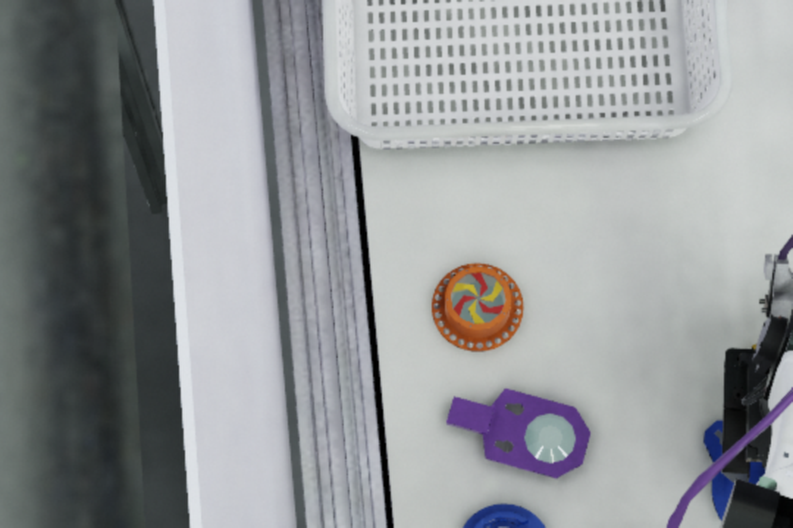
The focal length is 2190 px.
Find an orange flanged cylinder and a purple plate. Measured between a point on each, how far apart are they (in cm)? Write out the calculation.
Orange flanged cylinder: pixel (460, 302), depth ≈ 188.7 cm
Purple plate: pixel (545, 437), depth ≈ 185.8 cm
Difference across the image ≈ 13.4 cm
Depth difference = 188.7 - 185.8 = 2.9 cm
Straight-line distance = sqrt(difference across the image^2 + depth difference^2) = sqrt(13.4^2 + 2.9^2) = 13.7 cm
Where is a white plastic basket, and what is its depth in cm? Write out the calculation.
Location: (356, 68)
Opposite edges: (324, 74), (732, 74)
Size in the image = 732 - 324 = 408 px
Physical size ≈ 34.5 cm
Depth = focal length * physical size / size in the image = 2190 * 34.5 / 408 = 185.2 cm
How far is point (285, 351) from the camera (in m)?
2.701
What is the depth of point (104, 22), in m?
1.990
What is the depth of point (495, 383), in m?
1.893
